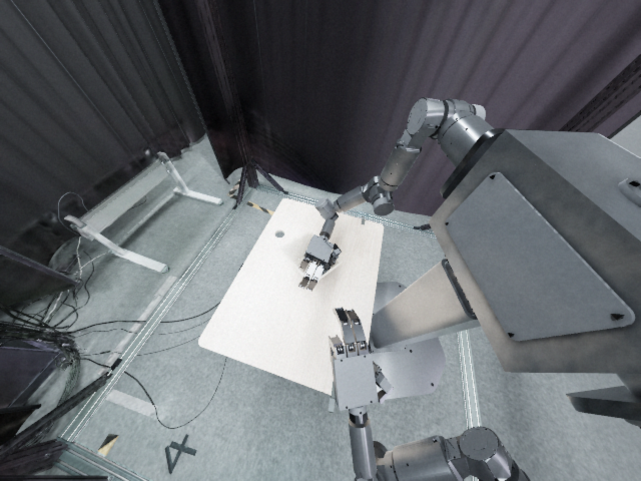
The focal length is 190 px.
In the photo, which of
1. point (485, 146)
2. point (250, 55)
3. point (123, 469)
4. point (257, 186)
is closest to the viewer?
point (485, 146)

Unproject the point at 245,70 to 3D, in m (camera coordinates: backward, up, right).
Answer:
(-1.485, 1.312, -0.577)

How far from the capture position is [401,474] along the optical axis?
0.390m

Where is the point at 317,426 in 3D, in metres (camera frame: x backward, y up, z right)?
(-1.045, -1.011, -0.014)

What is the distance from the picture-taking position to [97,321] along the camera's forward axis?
1245 mm

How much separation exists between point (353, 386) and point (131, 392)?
137.9cm

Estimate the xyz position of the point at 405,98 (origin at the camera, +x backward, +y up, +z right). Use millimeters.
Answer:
(-1368, 1009, 603)

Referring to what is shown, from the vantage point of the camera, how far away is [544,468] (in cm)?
102.1

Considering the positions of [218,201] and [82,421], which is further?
[218,201]

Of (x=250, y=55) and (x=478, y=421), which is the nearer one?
(x=478, y=421)

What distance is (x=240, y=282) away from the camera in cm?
82.2

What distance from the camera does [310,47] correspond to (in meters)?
1.283

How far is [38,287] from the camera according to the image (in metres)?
1.195

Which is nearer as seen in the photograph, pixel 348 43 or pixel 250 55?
pixel 348 43

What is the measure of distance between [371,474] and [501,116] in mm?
1925

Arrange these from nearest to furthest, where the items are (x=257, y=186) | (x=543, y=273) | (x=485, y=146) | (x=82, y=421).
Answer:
(x=543, y=273) → (x=485, y=146) → (x=82, y=421) → (x=257, y=186)

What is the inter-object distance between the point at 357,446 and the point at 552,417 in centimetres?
161.5

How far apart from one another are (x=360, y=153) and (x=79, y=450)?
2.479m

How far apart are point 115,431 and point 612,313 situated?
1.793m

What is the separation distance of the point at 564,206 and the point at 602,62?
1721 mm

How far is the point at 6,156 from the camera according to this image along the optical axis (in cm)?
111.9

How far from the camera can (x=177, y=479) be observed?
2.973 ft

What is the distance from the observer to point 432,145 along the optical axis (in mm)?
1516
